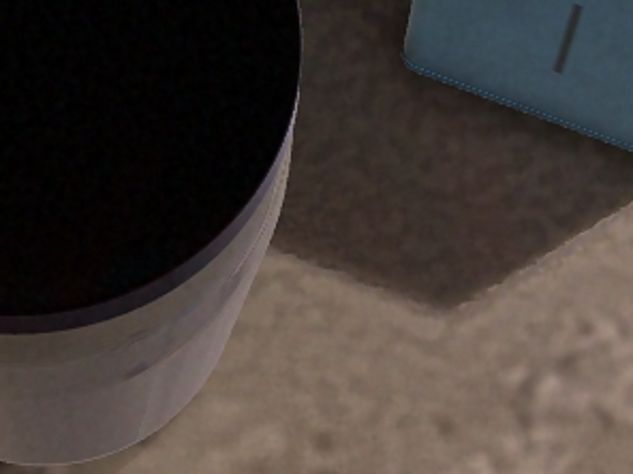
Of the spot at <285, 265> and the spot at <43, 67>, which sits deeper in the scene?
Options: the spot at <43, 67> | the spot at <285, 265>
the spot at <285, 265>

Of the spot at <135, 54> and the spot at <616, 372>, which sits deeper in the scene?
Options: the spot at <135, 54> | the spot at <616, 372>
the spot at <616, 372>

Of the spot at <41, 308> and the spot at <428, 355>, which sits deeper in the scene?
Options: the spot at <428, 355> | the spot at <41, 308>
the spot at <428, 355>

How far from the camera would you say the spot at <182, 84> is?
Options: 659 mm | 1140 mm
659 mm

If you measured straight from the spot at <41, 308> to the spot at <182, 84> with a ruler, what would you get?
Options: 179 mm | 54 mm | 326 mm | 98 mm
54 mm

